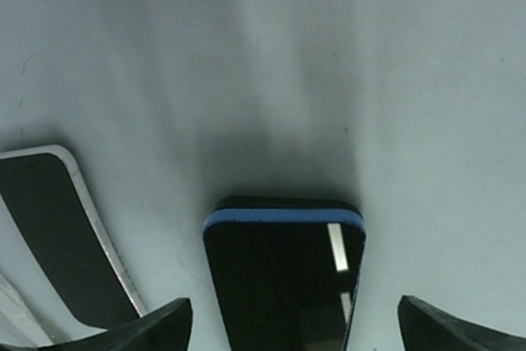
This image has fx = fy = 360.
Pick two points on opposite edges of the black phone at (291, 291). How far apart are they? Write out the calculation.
Actual span ≈ 7.0 cm
Endpoints: (214, 291), (356, 291)
Apparent span = 356 - 214 = 142 px
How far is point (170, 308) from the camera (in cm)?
11.9
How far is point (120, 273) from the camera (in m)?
0.192
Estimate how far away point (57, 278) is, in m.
0.200
